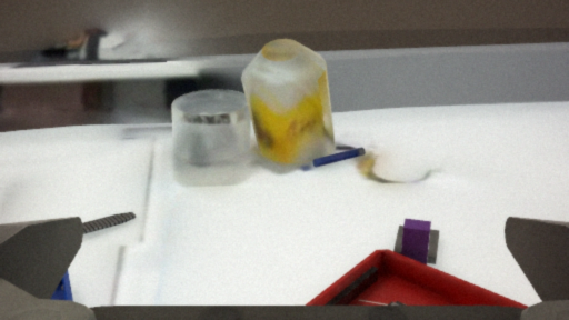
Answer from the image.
What's the range from the camera to the blue stick at <345, 155>? Give it in cm. Number only.
=> 55.5
What's the range from the camera to the bottle at <269, 91>? Give it in cm. Number only.
=> 51.4
What's the range from the camera to the spot at <188, 311>? Give it in cm. Number only.
=> 8.1
What's the range from the camera to the cup at <212, 127>? Give it in cm. Number only.
=> 54.2
